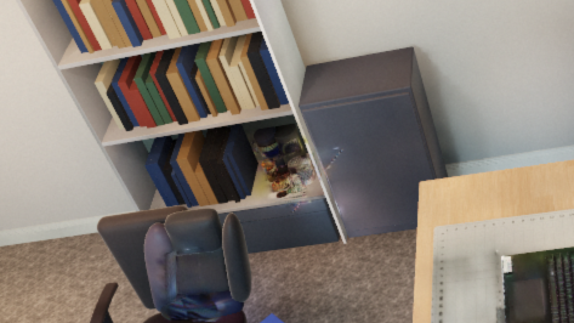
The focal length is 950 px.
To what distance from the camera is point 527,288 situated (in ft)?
7.462

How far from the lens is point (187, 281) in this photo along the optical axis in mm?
3136

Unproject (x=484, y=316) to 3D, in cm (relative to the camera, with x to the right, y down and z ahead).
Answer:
(48.2, 37.7, 227.4)

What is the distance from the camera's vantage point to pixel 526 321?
86.64 inches

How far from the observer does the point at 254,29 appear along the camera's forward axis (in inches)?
129.62

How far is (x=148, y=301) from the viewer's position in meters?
3.275

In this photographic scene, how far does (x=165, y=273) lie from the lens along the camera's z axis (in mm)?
3056

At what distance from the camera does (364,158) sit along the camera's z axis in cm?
362.2

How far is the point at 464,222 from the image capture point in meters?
2.542

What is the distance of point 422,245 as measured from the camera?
2.525 m

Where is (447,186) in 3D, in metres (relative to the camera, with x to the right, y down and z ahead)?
(0.456, 0.071, 2.674)
